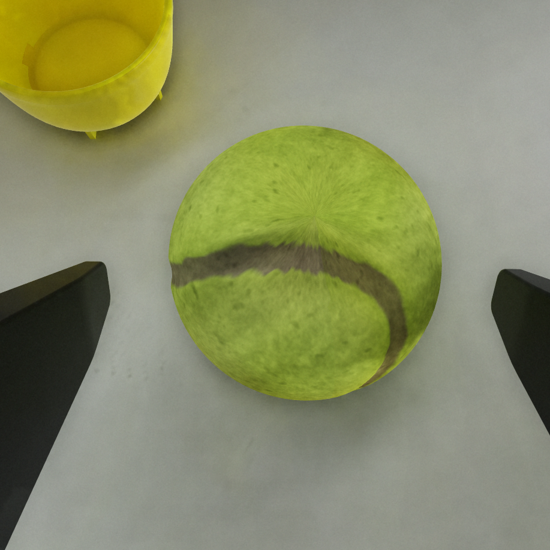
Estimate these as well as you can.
### Depth of the spot at pixel x=103, y=441 from the viewer?
a. 5.5in
b. 3.0in
c. 18.4in
d. 10.1in
a. 5.5in

### What depth would a depth sensor at the camera report for the spot at pixel x=146, y=300?
a. 0.7in
b. 2.9in
c. 1.4in
d. 5.9in
d. 5.9in

### How far from the camera would you say the tennis ball at x=358, y=275 is?
a. 2.0in
b. 6.1in
c. 3.5in
c. 3.5in

### how far away is the spot at pixel x=496, y=161 from the camera in this shot
a. 6.4in
b. 13.8in
a. 6.4in

